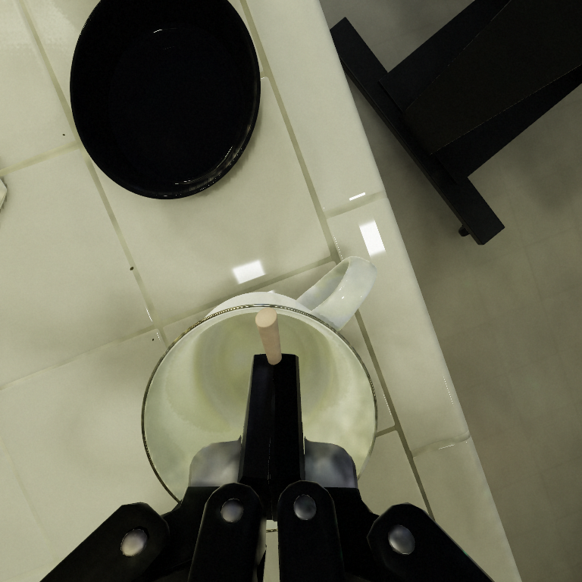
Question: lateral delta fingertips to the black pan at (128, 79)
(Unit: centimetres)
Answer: Roughly 8.0 cm to the left.

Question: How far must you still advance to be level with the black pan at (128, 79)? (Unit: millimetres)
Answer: Close to 167 mm.

